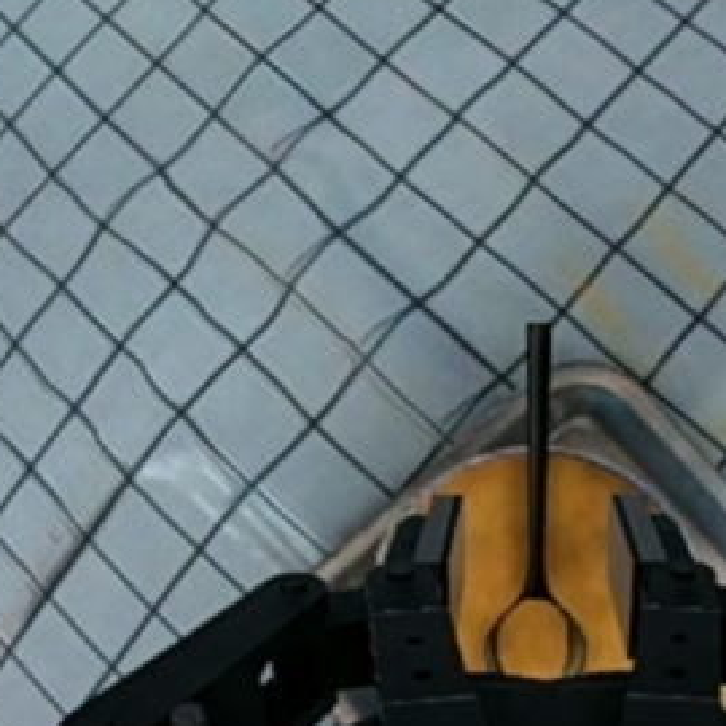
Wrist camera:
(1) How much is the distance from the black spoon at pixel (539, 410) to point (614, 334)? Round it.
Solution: approx. 9 cm
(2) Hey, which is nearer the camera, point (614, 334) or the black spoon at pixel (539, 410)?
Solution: the black spoon at pixel (539, 410)
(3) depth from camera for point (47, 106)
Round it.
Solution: approx. 41 cm
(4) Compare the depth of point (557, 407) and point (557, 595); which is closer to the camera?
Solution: point (557, 595)
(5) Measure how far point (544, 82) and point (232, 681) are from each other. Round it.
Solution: approx. 32 cm
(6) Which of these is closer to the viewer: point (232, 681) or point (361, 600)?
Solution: point (232, 681)
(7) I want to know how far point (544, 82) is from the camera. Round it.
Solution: approx. 37 cm
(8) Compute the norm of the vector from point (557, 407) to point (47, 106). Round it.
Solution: approx. 30 cm
